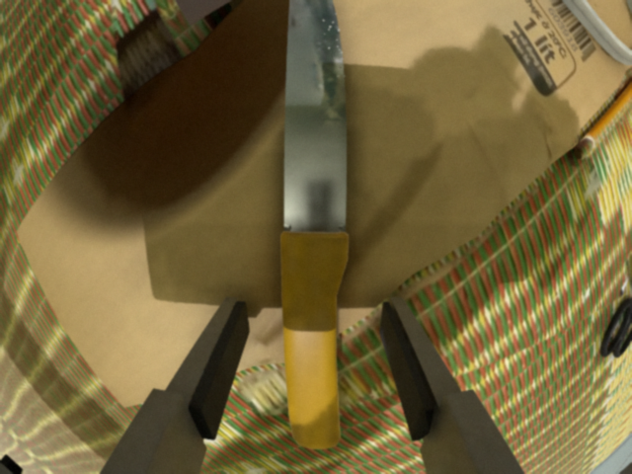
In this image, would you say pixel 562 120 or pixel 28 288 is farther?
pixel 28 288

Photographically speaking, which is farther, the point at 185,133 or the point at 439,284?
the point at 439,284

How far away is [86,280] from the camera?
3.79 inches

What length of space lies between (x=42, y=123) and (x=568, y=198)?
26.4 centimetres

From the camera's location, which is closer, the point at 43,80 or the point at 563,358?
the point at 43,80

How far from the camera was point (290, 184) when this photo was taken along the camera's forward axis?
0.083 m

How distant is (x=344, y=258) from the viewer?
0.274 ft

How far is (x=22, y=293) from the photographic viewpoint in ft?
0.362

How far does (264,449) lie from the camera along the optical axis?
12.6cm

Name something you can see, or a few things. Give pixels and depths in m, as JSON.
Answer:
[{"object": "orange pencil", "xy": [593, 140], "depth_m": 0.083}]

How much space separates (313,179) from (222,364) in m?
0.057

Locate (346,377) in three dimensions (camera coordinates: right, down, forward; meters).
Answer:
(0.013, 0.062, 0.114)

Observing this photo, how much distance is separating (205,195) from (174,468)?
0.078 m

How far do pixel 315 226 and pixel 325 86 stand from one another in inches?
1.68

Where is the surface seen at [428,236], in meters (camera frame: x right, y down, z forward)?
(0.038, 0.000, 0.091)

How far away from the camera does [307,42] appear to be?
74 mm

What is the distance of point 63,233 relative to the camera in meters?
0.092

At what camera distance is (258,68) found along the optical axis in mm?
80
